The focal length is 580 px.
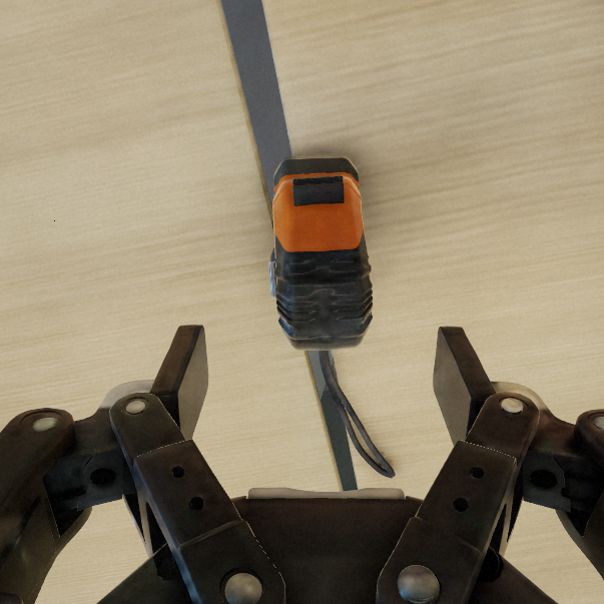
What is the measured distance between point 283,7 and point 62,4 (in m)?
0.086

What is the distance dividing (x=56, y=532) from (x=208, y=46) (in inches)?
7.39

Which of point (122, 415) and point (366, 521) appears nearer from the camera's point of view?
point (366, 521)

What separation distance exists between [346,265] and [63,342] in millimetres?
167

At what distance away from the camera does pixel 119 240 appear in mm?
269

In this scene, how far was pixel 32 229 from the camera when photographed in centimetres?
26.7

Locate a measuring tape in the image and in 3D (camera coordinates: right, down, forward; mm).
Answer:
(328, 220), at (9, -29, 204)

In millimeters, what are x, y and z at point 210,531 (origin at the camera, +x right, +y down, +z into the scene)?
(-14, 36, 93)

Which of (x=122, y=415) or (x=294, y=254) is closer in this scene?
(x=122, y=415)

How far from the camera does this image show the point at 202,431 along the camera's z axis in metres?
0.316

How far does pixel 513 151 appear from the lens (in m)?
0.250

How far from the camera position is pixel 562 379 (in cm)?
30.1

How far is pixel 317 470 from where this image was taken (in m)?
0.328

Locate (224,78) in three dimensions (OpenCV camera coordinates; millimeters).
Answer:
(-32, -92, 238)

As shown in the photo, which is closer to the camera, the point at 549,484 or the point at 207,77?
the point at 549,484

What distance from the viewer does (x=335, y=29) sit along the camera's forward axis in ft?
0.753

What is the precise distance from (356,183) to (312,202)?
0.035 meters

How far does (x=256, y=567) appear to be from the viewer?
0.085 metres
